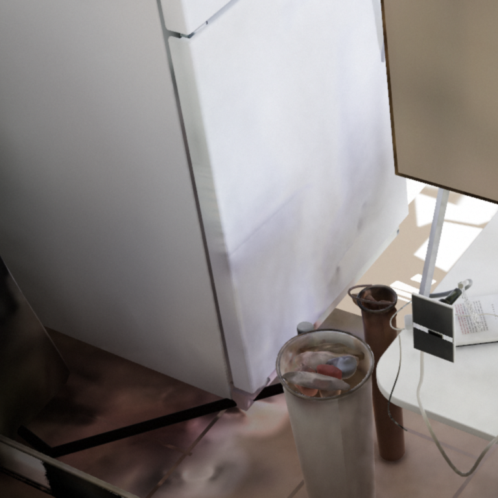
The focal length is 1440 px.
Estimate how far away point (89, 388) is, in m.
3.516
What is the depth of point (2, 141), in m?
3.273
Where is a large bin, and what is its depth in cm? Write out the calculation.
Position in the image: (330, 384)
Opposite edges: (288, 413), (372, 413)
Size in the image = 372 - 288 = 84 px
Real size ~ 17.2 cm
Depth = focal length * real size / size in the image = 1440 * 17.2 / 84 = 294.9 cm
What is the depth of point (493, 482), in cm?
317.3
